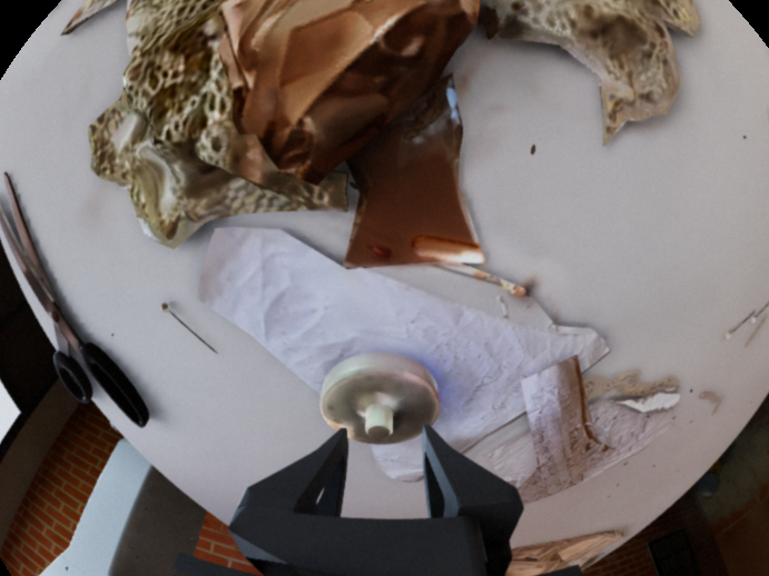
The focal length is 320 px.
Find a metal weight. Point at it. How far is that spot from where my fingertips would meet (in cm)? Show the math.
Where the fingertips would meet: at (384, 436), depth ≈ 15.5 cm
Metal weight: at (383, 395), depth ≈ 16.7 cm
Ahead = object depth - fingertip depth = 16.7 - 15.5 = 1.2 cm
Right of the fingertips ≈ -0.1 cm
Down from the fingertips ≈ -1.9 cm
Distance = √(ahead² + right² + down²) = √(1.2² + (-0.1)² + (-1.9)²) = 2.2 cm
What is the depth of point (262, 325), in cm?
15.7
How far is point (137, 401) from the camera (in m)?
0.192
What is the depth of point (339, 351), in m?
0.167
